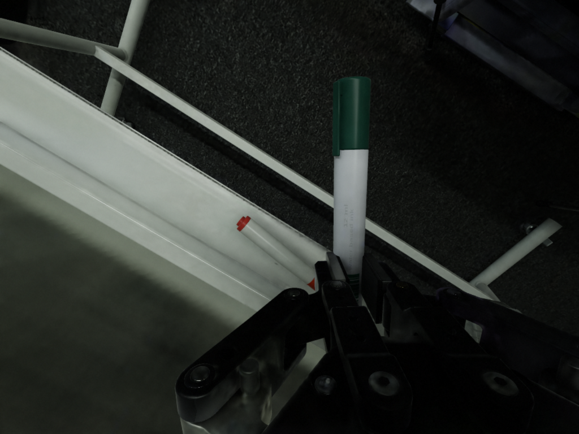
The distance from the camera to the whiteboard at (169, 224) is 0.295 m.
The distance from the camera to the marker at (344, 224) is 0.147 m.
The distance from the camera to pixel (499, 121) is 0.802 m.
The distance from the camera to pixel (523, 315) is 0.097 m.
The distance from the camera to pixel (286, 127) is 0.887 m.
